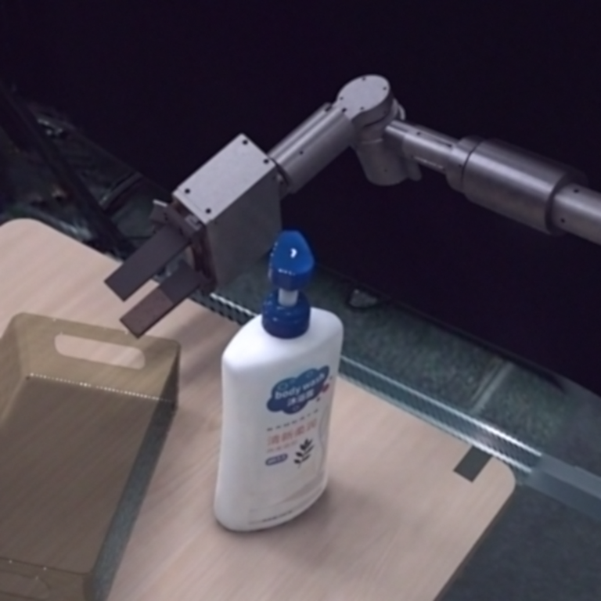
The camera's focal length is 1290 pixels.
> Give the depth of the white pump bottle at (x=286, y=409) relative to the camera. [centimetres] Leave out the unit.
98.0
> how far is it the white pump bottle at (x=286, y=409) to the spot at pixel (x=129, y=300)
[centimetres] Leave out the unit.
34.3
> If I drew a straight line from the spot at pixel (x=427, y=593) to the spot at pixel (x=224, y=537), how long would it be (centimetres)? Leave out the unit.
17.2
> What's the 3D distance the spot at pixel (x=566, y=221) to the spot at pixel (x=451, y=523) (centimetres)? Leave out the unit.
27.2
> does the camera sit more than 200 cm from the spot at pixel (x=566, y=221)
Return a boolean.
false
> Does the camera see the spot at pixel (x=129, y=300) from a shorter distance than the spot at pixel (x=181, y=221)? Return a boolean.
false
